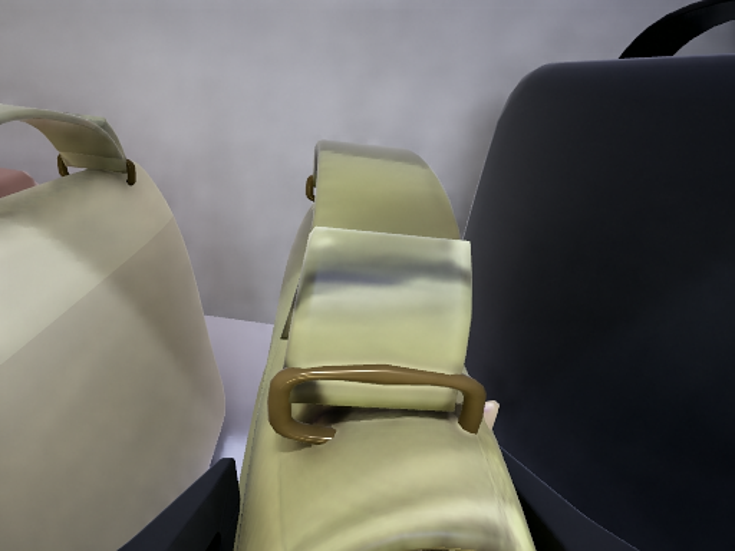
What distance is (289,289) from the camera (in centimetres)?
14.1

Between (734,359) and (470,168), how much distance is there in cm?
26.2

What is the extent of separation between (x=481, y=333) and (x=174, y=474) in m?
0.156

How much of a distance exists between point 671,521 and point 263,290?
0.327 m

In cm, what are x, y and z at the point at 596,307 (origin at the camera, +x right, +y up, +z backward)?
(7.9, -1.1, -16.4)

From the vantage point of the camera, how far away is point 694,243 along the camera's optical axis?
0.432ft

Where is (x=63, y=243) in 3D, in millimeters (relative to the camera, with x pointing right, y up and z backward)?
(-97, 10, -152)

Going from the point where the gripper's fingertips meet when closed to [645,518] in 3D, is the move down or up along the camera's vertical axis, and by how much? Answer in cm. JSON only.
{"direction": "down", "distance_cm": 2.4}

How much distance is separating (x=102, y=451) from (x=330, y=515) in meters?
0.116

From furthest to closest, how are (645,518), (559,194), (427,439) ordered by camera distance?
(559,194)
(645,518)
(427,439)

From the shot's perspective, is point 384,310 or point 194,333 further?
point 194,333

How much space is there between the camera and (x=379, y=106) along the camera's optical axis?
0.346m

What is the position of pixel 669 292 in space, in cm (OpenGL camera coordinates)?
(8.7, -0.5, -13.7)

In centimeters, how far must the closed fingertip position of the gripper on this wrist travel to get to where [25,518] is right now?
7.9

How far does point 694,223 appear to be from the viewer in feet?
0.436

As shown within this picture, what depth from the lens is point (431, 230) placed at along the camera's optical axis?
8.5 cm

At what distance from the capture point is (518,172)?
0.232 metres

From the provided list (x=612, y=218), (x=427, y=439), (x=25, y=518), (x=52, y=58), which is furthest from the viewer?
(x=52, y=58)

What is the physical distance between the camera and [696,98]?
141 mm

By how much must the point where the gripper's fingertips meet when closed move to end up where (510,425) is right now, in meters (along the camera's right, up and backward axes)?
(0.065, -0.022, -0.102)

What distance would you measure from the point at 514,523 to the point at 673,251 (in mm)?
110

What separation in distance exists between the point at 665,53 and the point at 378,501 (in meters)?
0.236

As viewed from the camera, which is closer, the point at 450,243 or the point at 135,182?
the point at 450,243

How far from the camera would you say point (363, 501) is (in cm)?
6.1

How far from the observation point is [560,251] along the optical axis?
7.40 inches

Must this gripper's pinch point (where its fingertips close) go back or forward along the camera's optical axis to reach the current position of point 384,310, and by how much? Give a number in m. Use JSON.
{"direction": "back", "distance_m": 0.039}

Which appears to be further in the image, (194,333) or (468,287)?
(194,333)
